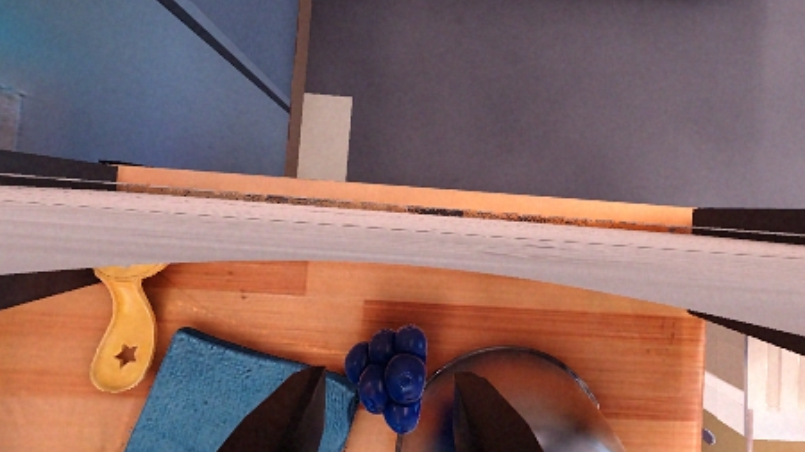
Advance the TCP 2 cm along its approach direction: would it remain short of the yellow brush? -> Yes.
To get the tool pointing straight at the surface at (408, 361), which way do I go and by how much? -> 0.7 cm right, then 0.6 cm up.
Which way is the yellow brush, left or right of the gripper jaws? -> Left.
